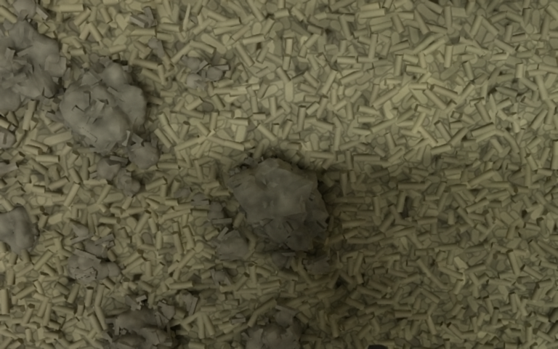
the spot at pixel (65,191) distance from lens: 181 millimeters
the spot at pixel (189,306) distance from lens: 190 millimeters
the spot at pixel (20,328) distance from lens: 193 millimeters
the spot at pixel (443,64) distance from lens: 174 millimeters
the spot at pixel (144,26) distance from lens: 162 millimeters
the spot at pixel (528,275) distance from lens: 193 millimeters
